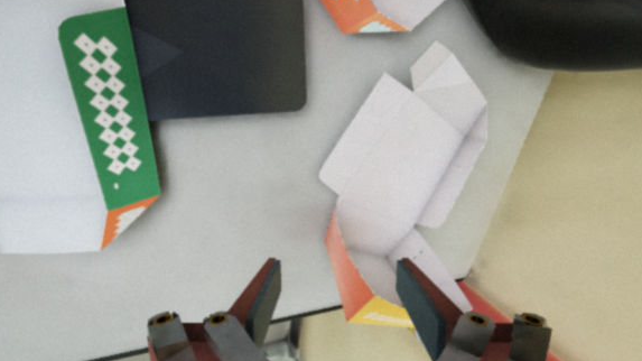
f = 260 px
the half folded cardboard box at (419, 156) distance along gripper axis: 10 centimetres.
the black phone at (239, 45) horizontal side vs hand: Left.
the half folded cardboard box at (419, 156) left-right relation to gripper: Right.
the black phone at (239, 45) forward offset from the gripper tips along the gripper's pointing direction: 2 centimetres.
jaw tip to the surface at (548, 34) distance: 22 centimetres.
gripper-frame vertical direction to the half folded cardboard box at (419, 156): Up.
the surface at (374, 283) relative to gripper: Right by 4 centimetres; down by 5 centimetres; forward by 8 centimetres.
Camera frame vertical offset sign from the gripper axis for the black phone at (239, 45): Up.
